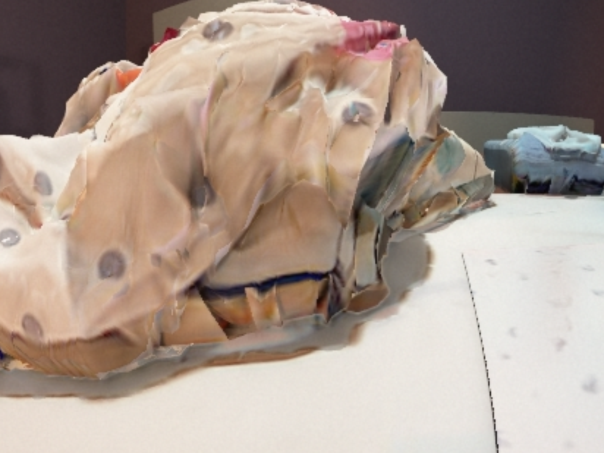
d(the spot at 439,154, the light blue cloth at pixel 568,147):
19.6 centimetres
the light blue cloth at pixel 568,147 depth from viewpoint:
28.3 centimetres
nearer item, the spot at 273,198 vs the spot at 145,314:
the spot at 145,314
